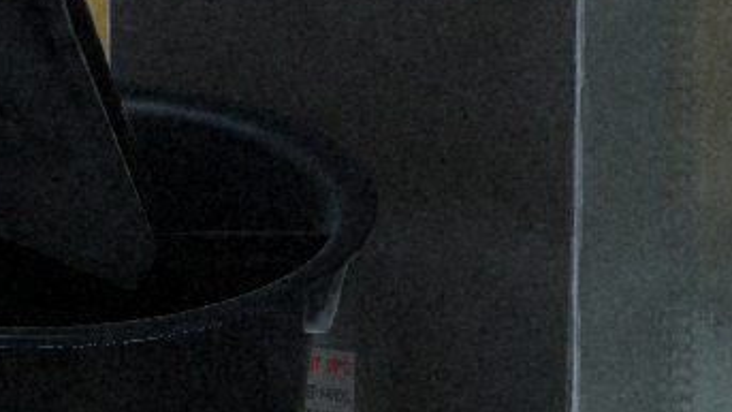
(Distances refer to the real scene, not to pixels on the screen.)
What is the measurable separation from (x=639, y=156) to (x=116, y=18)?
0.179 m

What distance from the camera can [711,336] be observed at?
75.5cm

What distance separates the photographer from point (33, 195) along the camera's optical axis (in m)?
0.628

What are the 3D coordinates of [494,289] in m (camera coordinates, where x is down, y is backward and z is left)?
(0.022, -0.723, -0.034)

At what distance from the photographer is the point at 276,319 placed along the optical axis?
2.122 feet

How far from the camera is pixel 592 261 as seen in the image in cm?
71.0

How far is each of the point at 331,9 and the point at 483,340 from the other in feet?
0.340

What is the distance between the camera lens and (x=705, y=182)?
0.746 metres

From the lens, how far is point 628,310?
0.724 metres

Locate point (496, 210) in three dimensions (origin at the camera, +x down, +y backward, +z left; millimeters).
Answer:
(1, -721, -35)

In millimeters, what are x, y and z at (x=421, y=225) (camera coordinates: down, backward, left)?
(5, -738, -15)

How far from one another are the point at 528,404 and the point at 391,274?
57 mm

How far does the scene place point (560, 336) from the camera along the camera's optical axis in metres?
0.709

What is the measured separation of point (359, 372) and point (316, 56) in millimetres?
90

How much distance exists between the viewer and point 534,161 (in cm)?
71.1

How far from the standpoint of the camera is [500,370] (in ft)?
2.373
